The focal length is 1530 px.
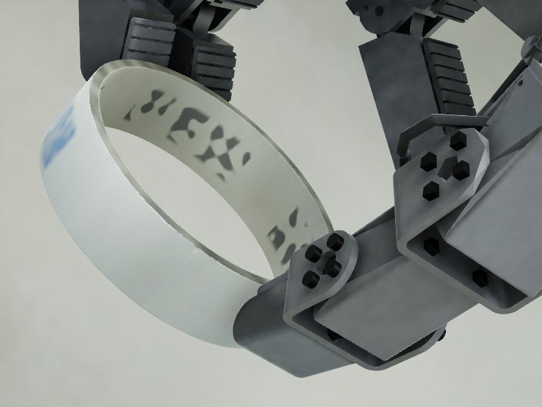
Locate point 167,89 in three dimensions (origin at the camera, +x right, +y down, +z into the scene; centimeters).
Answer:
(-2.9, -3.2, 43.5)

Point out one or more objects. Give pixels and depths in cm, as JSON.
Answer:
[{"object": "empty tape roll", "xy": [161, 248], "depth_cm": 37.3}]

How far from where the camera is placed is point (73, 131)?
0.39m

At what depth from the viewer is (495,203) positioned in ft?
1.05

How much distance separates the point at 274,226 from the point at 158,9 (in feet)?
0.23

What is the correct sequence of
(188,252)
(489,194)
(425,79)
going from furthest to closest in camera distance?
(425,79) → (188,252) → (489,194)

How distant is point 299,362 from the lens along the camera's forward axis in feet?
1.23

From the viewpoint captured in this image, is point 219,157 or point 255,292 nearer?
point 255,292

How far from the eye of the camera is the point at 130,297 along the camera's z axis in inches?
14.97

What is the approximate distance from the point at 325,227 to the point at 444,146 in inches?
4.02

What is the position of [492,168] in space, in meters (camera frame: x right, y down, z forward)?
(0.046, -0.007, 0.321)

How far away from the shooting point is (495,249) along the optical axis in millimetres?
327

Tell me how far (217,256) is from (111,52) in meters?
0.08

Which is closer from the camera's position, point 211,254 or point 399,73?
point 211,254

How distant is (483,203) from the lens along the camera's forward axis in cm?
32.0

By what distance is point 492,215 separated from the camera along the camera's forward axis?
12.67 inches

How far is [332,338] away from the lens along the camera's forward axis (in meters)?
0.36

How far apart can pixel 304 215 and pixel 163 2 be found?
0.251ft
